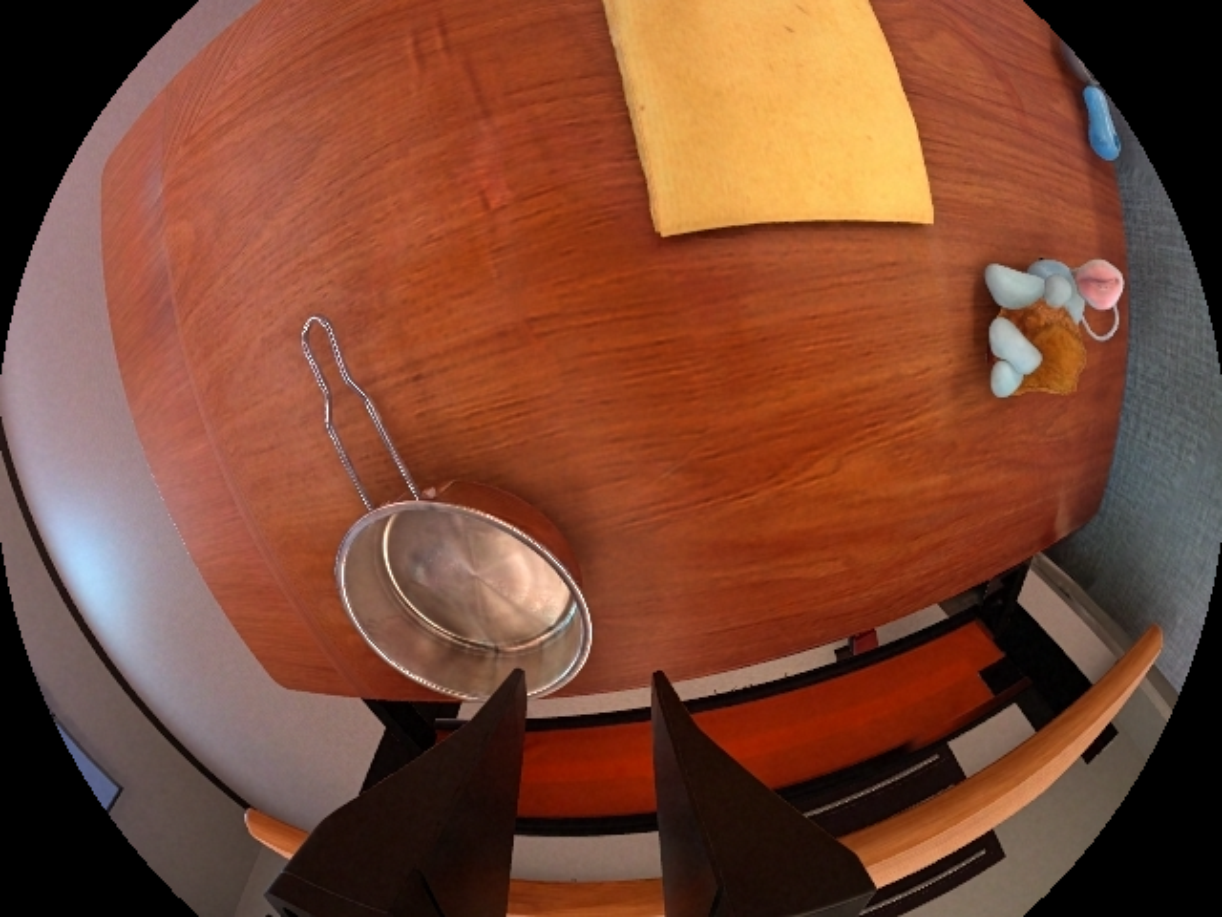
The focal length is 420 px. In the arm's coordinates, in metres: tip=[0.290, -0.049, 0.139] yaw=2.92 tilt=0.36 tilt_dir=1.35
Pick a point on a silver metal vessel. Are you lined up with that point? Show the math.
Silver metal vessel: at (482, 616)
Spot straight below the gripper: (595, 564)
Gap right in the picture ≈ -0.050 m
Gap up in the picture ≈ -0.029 m
Picture right, in the arm's axes = (cos(yaw), sin(yaw)) = (cos(2.92), sin(2.92)) = (-0.976, 0.220)
Picture up, in the arm's axes = (-sin(yaw), cos(yaw)) = (-0.220, -0.976)
Move = gap right * picture right + gap up * picture up = -0.050 * (-0.976, 0.220) + (-0.029) * (-0.220, -0.976) = (0.055, 0.017) m
New position = tip + move = (0.290, -0.049) + (0.055, 0.017) = (0.345, -0.032) m
Length of the move = sqrt(0.055^2 + 0.017^2) = 0.058 m
Lined up (within 0.02 m)? 0.058 >= 0.02, so no
